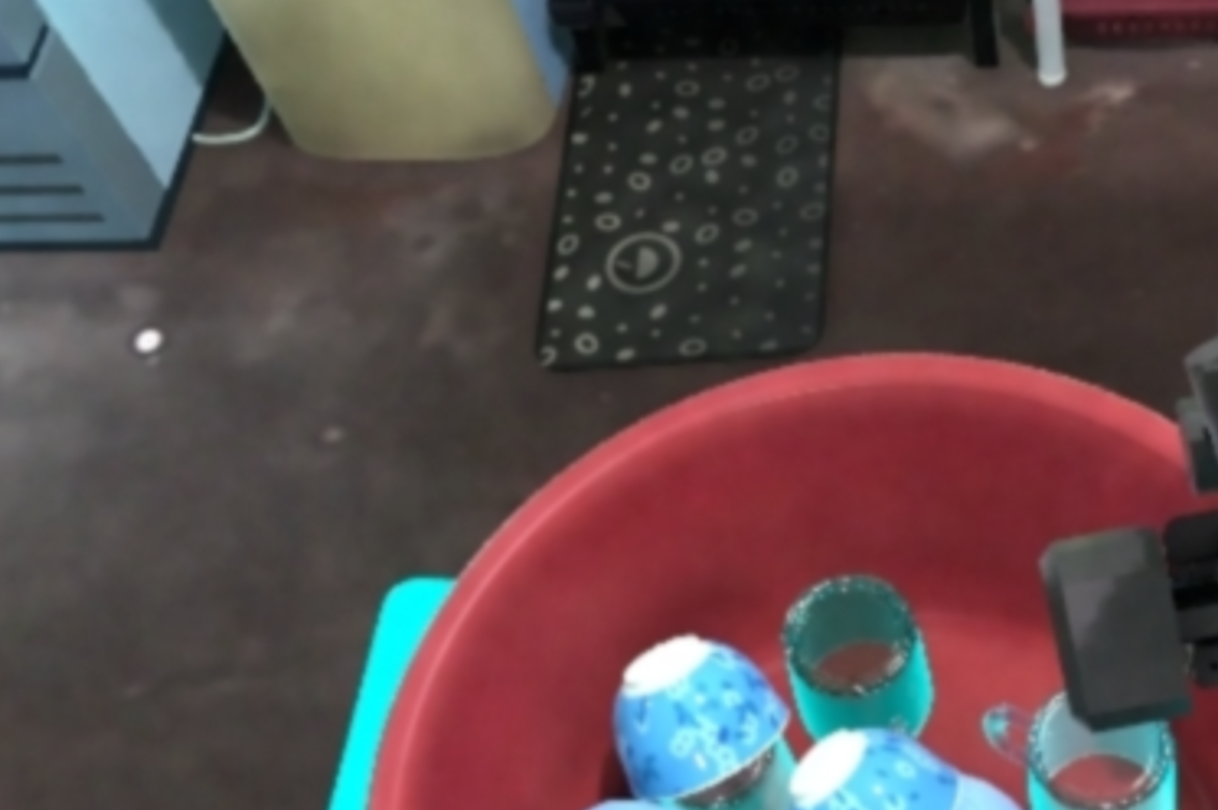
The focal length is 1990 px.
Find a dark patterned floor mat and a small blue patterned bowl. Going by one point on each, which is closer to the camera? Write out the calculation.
Dark patterned floor mat: at (723, 112), depth ≈ 210.7 cm
Small blue patterned bowl: at (684, 684), depth ≈ 87.7 cm
Depths: 87.7 < 210.7
Answer: small blue patterned bowl
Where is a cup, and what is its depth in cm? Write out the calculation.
Location: (876, 635)
Edge pixels: (786, 658), (923, 658)
Size in the image = 923 - 786 = 137 px
Real size ≈ 6.3 cm
Distance = focal length · real size / size in the image = 1990 · 6.3 / 137 = 91.5 cm
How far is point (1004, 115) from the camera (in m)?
2.04
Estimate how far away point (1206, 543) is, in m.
0.66
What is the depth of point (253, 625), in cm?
188.5
